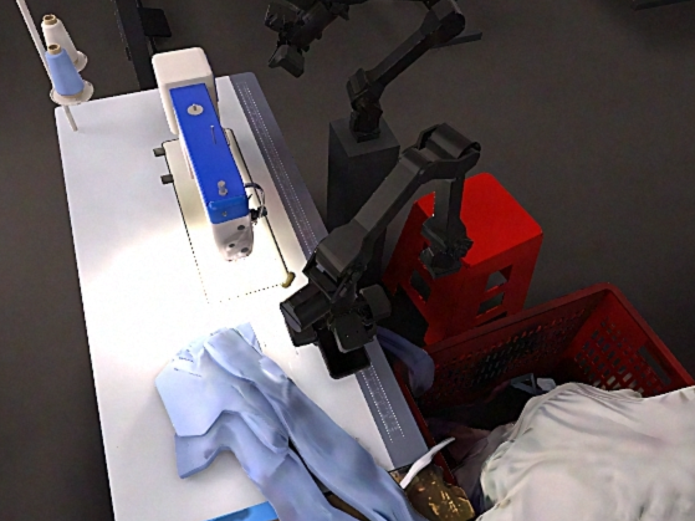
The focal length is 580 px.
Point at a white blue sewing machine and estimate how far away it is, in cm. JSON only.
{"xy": [233, 202], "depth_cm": 102.4}
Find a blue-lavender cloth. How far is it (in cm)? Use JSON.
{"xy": [423, 372], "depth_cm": 133.9}
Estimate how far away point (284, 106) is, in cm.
267.3
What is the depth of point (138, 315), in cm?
113.9
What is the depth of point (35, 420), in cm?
174.8
